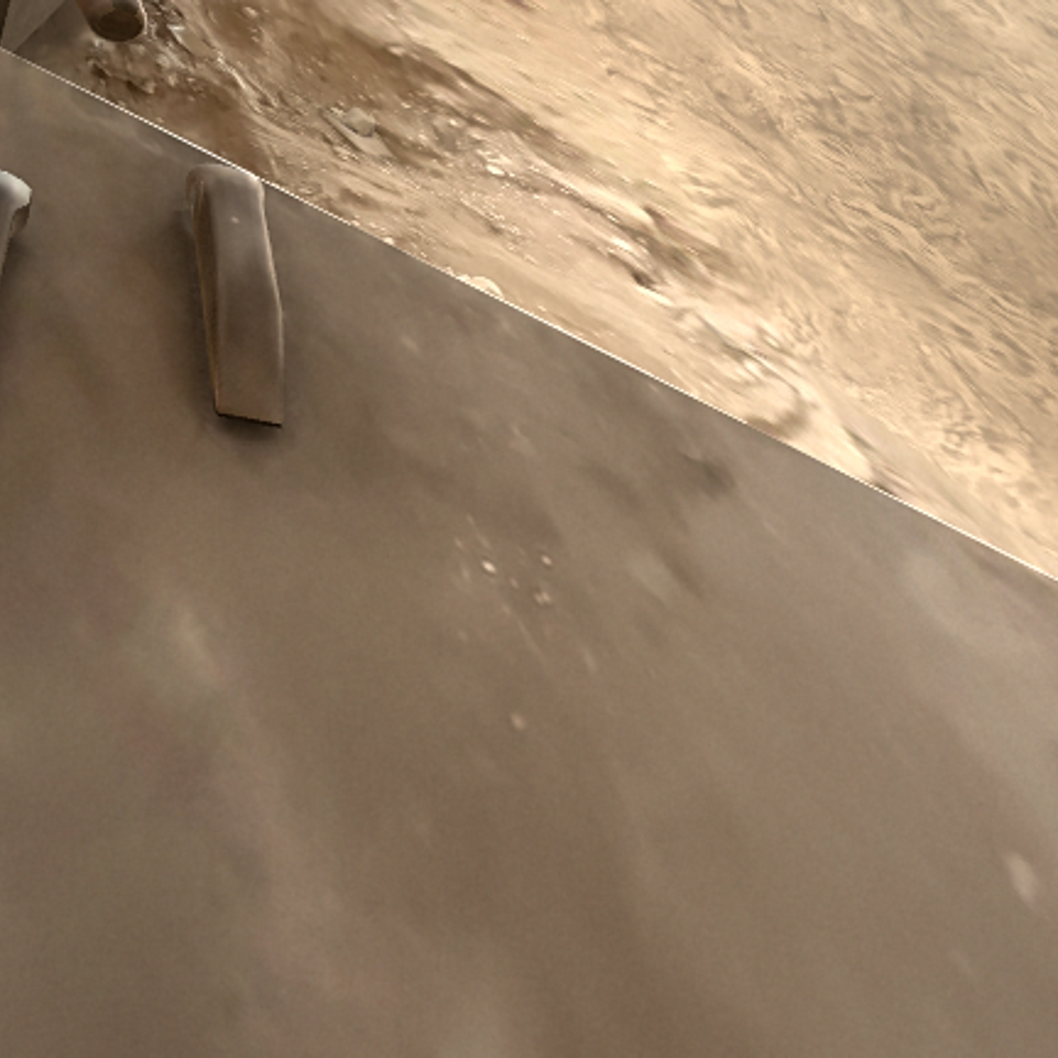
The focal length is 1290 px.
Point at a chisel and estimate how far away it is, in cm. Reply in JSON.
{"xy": [241, 263], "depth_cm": 42.2}
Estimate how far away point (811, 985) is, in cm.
35.3
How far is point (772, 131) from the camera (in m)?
0.904
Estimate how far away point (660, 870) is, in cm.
35.6
